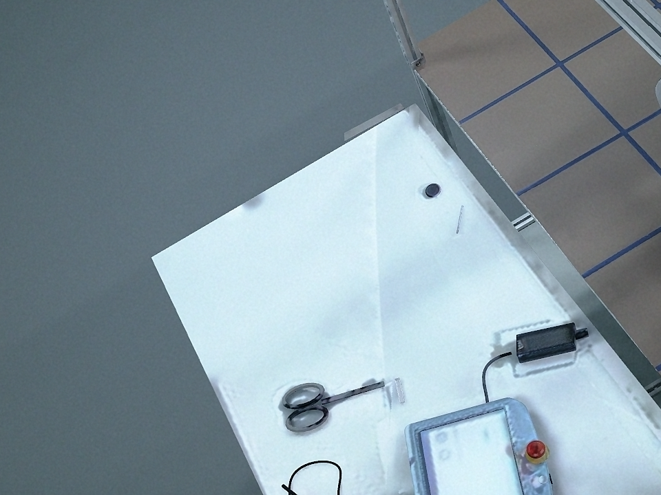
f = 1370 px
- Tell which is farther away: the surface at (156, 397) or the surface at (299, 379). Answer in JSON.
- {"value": "surface at (156, 397)"}
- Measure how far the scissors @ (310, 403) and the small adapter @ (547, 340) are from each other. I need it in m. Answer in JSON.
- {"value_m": 0.46}
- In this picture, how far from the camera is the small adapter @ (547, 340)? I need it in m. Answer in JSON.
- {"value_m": 2.47}
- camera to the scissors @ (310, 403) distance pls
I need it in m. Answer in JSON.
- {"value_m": 2.56}
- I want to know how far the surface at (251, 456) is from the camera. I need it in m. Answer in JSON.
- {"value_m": 2.54}
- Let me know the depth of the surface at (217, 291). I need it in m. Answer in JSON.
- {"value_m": 2.81}
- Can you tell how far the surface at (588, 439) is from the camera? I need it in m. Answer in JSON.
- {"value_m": 2.35}
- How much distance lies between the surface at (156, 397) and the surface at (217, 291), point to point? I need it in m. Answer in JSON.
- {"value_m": 0.93}
